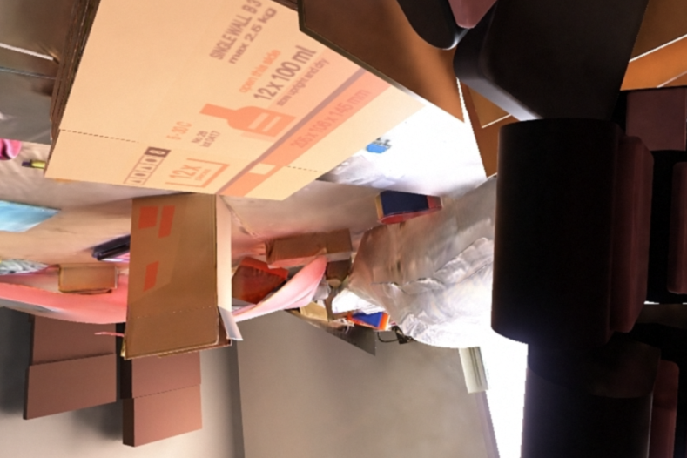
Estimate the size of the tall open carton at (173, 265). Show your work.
Physical size ≈ 30.1 cm
Edge pixels: (167, 195), (182, 353)
Apparent size = √((182 − 167)² + (353 − 195)²) = 159 px
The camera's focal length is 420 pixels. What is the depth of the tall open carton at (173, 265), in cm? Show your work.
Depth = focal length × physical size ÷ apparent size = 420 × 30.1 ÷ 159 = 79.5 cm
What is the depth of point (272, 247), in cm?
123.7
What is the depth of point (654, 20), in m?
0.177
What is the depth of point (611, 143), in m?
0.048
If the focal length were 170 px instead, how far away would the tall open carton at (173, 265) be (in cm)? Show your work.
Depth = focal length × physical size ÷ apparent size = 170 × 30.1 ÷ 159 = 32.2 cm
